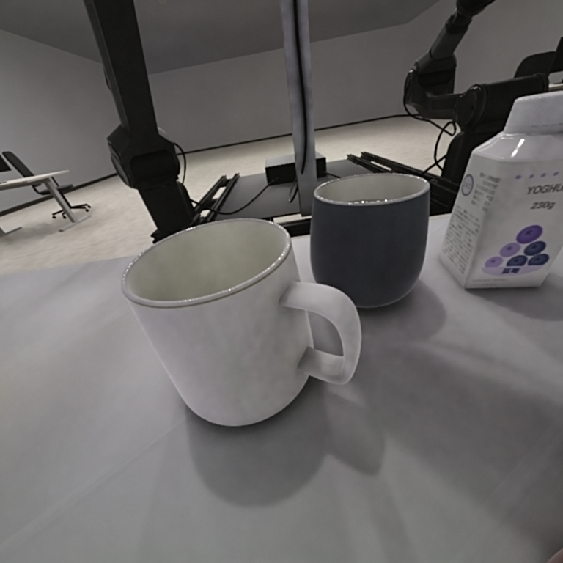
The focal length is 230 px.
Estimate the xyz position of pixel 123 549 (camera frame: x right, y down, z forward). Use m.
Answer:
(-0.067, 0.114, 0.096)

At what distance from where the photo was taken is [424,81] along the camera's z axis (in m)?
0.545

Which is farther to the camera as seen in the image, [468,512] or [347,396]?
[347,396]

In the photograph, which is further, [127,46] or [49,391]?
[127,46]

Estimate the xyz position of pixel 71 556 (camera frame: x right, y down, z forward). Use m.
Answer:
(-0.090, 0.118, 0.097)

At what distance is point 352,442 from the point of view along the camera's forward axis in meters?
0.115

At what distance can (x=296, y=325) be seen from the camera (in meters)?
0.114

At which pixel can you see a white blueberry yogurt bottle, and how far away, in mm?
[509,211], 150 mm

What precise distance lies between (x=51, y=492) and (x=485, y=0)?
0.800m

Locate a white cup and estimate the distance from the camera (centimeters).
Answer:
(228, 360), 9.6 centimeters

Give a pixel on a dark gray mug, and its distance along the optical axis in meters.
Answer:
(366, 226), 0.144 meters

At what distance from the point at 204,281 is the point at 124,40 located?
0.326 m

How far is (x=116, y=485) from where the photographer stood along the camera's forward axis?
0.377 feet

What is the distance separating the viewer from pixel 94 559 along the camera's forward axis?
0.095 meters

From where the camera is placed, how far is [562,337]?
0.144 m

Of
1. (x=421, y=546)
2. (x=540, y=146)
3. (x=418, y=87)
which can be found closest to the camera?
(x=421, y=546)

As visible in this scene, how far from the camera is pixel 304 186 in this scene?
1.673ft

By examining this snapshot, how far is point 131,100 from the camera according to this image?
0.311 meters

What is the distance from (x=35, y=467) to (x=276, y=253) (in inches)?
7.20

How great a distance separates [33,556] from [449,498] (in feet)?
0.592
